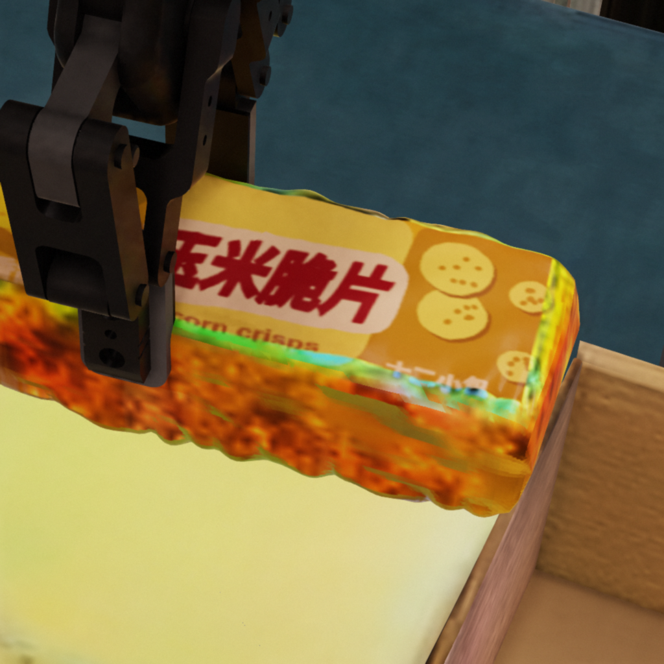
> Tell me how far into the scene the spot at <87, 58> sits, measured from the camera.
Roughly 40.5 cm.
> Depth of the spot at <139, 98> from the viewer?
Roughly 42.1 cm.
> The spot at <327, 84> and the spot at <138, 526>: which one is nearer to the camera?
The spot at <138, 526>.
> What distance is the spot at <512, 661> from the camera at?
Roughly 72.1 cm.
